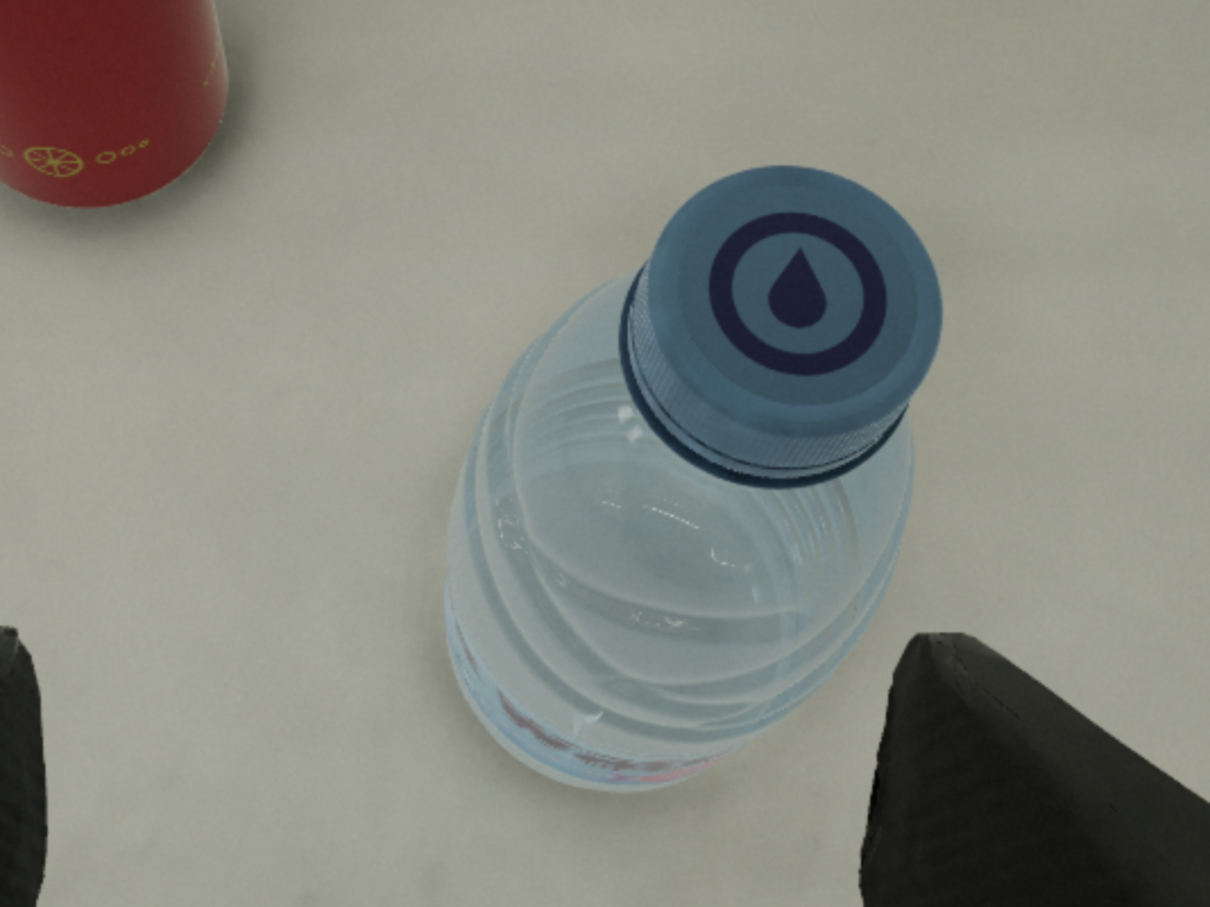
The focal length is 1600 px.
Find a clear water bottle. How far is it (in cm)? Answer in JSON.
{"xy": [594, 615], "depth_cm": 20.2}
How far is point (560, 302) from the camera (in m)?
0.34
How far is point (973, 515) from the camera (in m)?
0.33
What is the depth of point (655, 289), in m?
0.16
